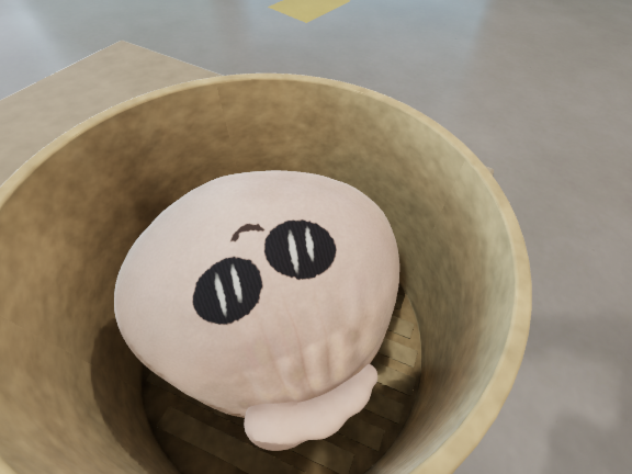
The distance of the toy dumpling at <227, 257> from the point at <281, 347> is about 3 centimetres.
The distance from the camera to the point at <155, 331> comes out to 9 centimetres.
In this image, the depth of the toy dumpling at <227, 257> is roughly 9 centimetres.
The distance from the camera to the point at <325, 319> comes out to 9 centimetres.
The point at <175, 64> lies at roughly 31 centimetres from the camera.
Given the point at <390, 328> and the point at <44, 428>, the farther one from the lens is the point at <390, 328>.
